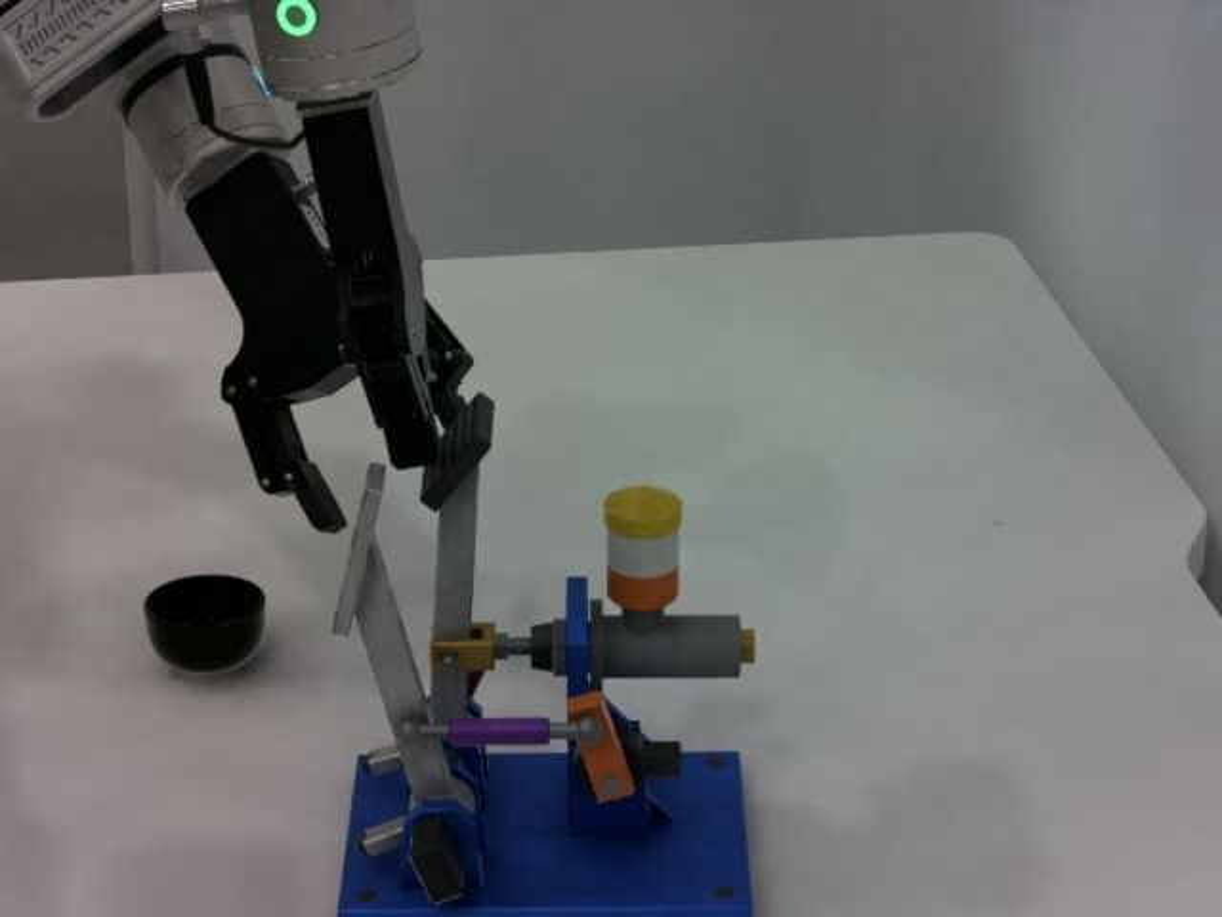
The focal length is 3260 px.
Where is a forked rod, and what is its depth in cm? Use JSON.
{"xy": [470, 658], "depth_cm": 121.5}
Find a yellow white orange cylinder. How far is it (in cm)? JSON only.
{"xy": [631, 511], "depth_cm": 118.8}
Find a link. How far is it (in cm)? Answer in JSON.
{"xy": [526, 736], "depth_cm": 116.1}
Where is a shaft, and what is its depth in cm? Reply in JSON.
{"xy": [432, 866], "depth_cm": 115.1}
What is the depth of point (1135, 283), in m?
1.608
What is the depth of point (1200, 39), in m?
1.481
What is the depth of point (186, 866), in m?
1.218
